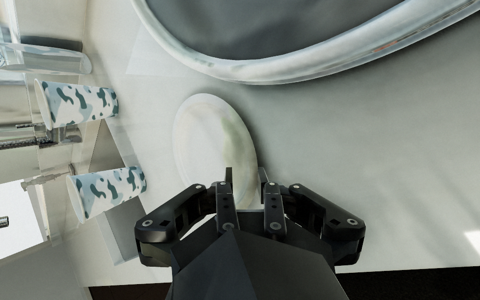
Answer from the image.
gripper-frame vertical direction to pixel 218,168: Down.
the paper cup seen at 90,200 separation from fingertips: 29.0 centimetres.
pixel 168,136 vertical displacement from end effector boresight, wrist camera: Up: 1.4 centimetres.
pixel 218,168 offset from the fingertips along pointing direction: 4.4 centimetres.
